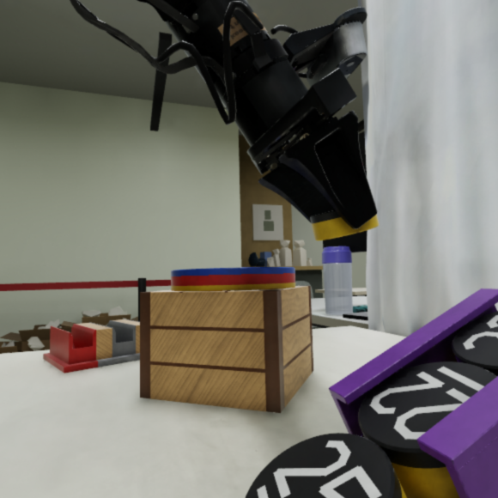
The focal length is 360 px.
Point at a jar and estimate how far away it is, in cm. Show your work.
Location: (342, 296)
Edge pixels: (337, 263), (338, 315)
Size in pixels = √((338 - 337)² + (315 - 263)²) = 52 px
Physical size ≈ 13.8 cm
Depth = focal length · physical size / size in pixels = 360 · 13.8 / 52 = 95.5 cm
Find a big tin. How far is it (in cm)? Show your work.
Location: (211, 281)
Edge pixels: (171, 280), (295, 277)
Size in pixels = √((295 - 171)² + (280 - 277)²) = 124 px
Physical size ≈ 11.9 cm
Depth = focal length · physical size / size in pixels = 360 · 11.9 / 124 = 34.5 cm
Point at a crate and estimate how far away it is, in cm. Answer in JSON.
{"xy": [268, 361], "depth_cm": 29.0}
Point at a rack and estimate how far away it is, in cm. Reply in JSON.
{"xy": [105, 347], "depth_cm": 46.6}
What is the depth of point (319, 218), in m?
0.272
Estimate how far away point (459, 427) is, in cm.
9.9
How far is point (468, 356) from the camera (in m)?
0.141
